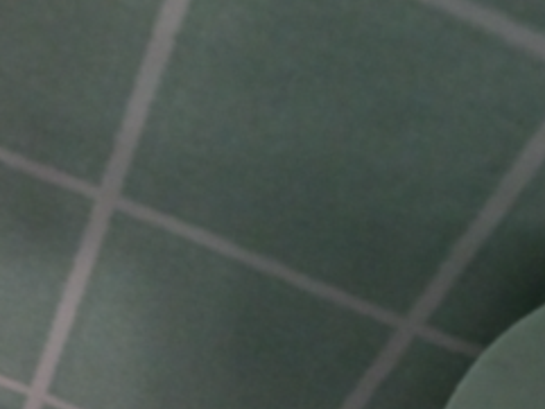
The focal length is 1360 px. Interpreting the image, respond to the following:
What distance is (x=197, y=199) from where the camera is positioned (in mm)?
157

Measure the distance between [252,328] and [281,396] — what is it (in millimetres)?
14

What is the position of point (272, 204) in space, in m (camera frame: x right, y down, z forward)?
(0.000, 0.000, 0.154)

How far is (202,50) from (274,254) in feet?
0.101

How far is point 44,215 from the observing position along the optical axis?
0.166 m

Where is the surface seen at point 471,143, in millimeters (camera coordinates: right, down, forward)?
(20, -6, 138)

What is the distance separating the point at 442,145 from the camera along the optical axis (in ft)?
0.458

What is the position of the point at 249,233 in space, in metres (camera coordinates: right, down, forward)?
(-0.003, 0.003, 0.158)

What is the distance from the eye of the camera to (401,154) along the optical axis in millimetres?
142

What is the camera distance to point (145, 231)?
0.536 ft

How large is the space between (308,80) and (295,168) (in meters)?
0.013

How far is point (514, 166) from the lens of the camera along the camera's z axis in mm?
139

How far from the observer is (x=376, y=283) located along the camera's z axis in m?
0.158

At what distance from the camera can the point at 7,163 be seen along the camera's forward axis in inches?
6.32

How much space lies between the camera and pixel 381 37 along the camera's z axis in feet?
0.431

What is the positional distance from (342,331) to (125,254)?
0.028 m
